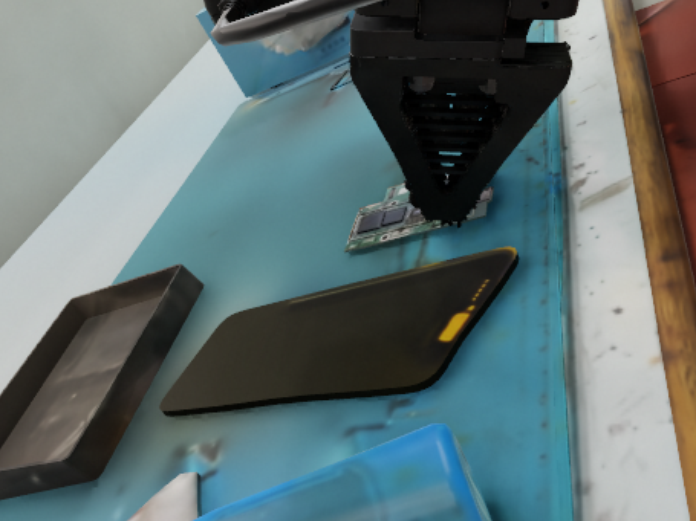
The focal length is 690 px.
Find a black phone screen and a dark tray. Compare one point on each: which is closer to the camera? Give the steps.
Black phone screen: pixel (250, 347), depth ~ 28.5 cm
Dark tray: pixel (107, 341), depth ~ 36.0 cm
Compare the depths: 28.5 < 36.0
Closer: black phone screen
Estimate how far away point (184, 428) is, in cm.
27.2
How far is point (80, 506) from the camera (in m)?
0.27
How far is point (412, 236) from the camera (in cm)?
29.9
